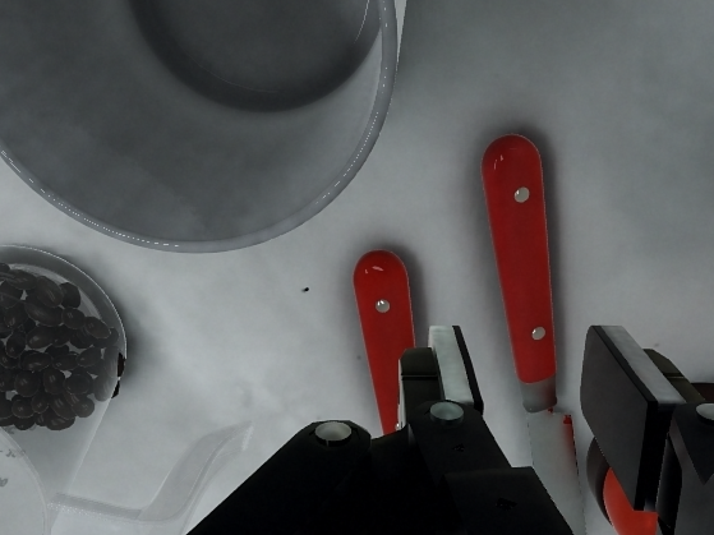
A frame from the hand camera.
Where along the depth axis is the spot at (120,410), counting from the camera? roughly 0.291 metres
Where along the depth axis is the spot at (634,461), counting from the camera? roughly 0.136 metres
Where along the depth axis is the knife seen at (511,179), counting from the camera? roughly 0.224 metres
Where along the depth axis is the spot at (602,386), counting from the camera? roughly 0.154 metres
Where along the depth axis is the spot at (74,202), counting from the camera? roughly 0.148 metres
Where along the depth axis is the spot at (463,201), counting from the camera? roughly 0.242 metres
